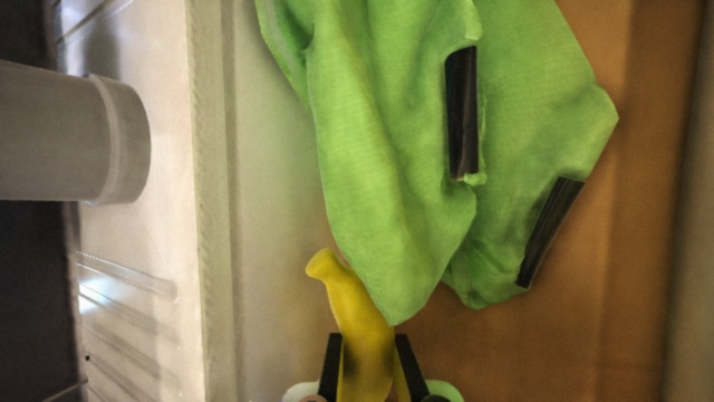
(1) How far is pixel <606, 308> located from the green cloth located at <472, 107>? Use a full sentence.
Solution: distance from pixel <606, 308> to the green cloth located at <472, 107> is roughly 9.7 cm
(2) As seen in the photo, which lies farther from the camera: pixel <55, 268> or the green cloth located at <472, 107>? Use a full sentence.
Solution: Comparing pixel <55, 268> with the green cloth located at <472, 107>, the object at greater depth is pixel <55, 268>.
(3) How far is pixel <606, 308> from me, looking through this camera? Use a full sentence.
Solution: From where the picture was taken, pixel <606, 308> is about 9.4 cm away.
